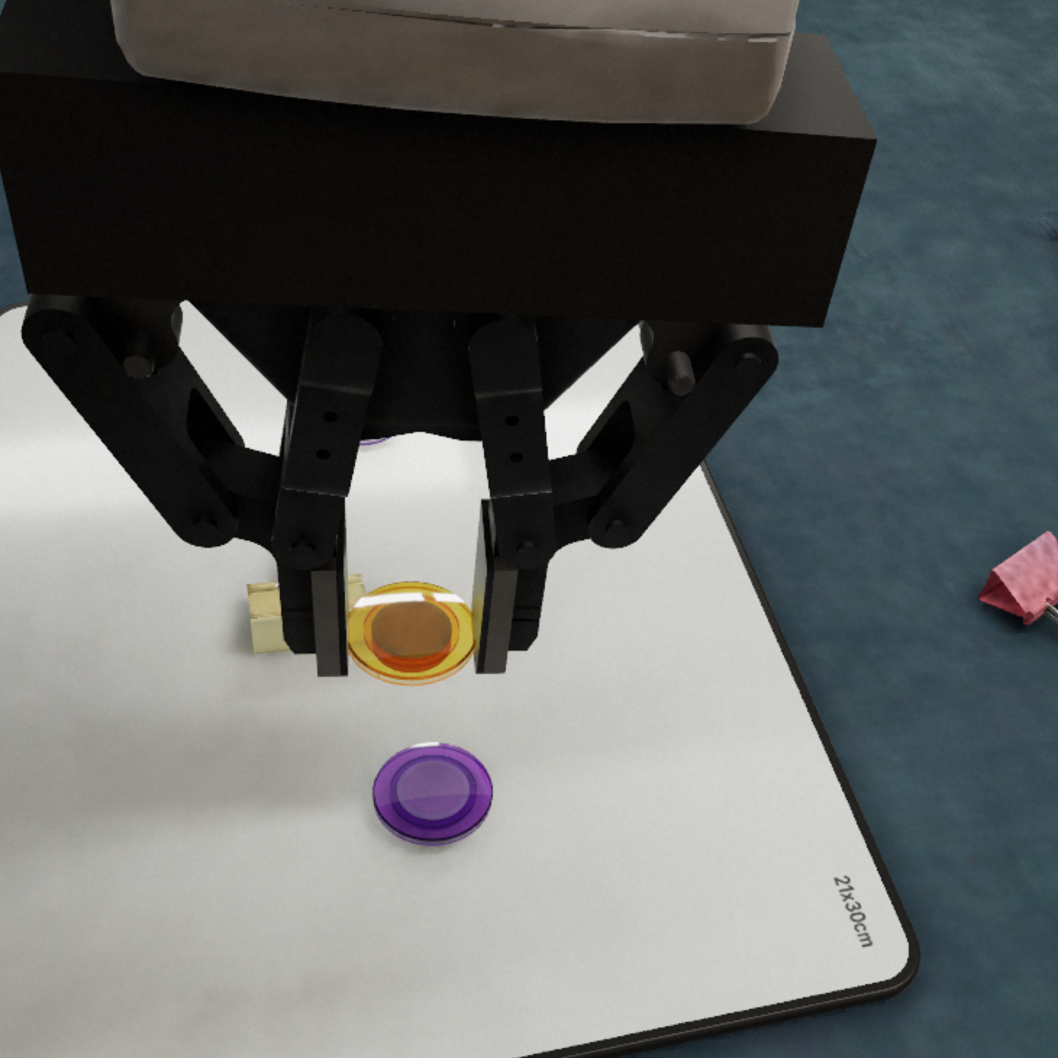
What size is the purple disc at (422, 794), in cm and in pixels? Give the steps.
True span ≈ 3.0 cm
Opposite edges: (372, 794), (492, 794)
Span in the image = 492 - 372 = 120 px
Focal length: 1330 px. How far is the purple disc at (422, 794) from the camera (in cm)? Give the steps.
Depth = focal length × true span / span in the image = 1330 × 3.0 / 120 = 33.2 cm
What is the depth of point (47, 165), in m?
0.133
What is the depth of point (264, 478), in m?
0.266
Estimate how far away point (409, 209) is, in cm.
14.3
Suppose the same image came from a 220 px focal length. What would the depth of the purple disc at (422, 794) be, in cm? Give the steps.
Depth = focal length × true span / span in the image = 220 × 3.0 / 120 = 5.5 cm
